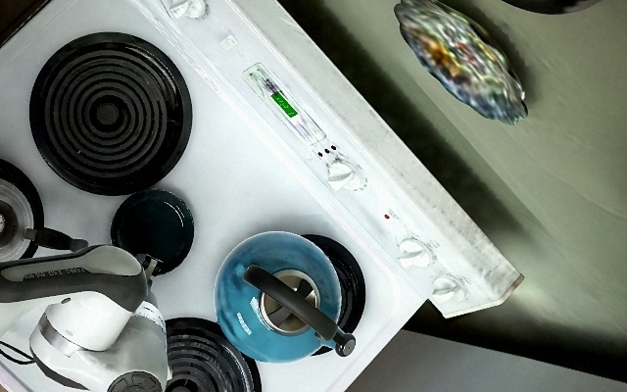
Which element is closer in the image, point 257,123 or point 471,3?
point 471,3

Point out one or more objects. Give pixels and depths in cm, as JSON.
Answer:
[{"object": "blue kettle", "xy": [237, 296], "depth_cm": 188.1}, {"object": "stove knob", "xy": [458, 293], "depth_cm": 189.1}, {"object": "silver gooseneck kettle", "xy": [45, 234], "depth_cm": 176.8}]

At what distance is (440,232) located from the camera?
1836 mm

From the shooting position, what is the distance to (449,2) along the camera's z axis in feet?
5.13

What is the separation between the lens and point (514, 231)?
6.617 feet

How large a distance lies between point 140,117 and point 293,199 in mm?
278

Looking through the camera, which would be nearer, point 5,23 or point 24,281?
point 24,281

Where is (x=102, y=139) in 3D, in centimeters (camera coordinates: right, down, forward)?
(-31.6, -8.4, 190.6)

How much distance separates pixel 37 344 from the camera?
5.217 ft

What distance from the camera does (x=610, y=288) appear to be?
190.7cm

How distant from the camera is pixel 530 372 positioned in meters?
2.13

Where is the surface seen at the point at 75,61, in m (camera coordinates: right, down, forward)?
(-0.353, -0.200, 1.890)

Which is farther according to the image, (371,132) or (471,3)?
(371,132)

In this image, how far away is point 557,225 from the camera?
186.7 cm

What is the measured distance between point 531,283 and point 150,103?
0.71 metres

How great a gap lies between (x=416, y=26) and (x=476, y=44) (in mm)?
104

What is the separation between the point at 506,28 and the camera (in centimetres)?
150.9

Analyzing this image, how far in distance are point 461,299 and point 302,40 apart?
1.507 feet
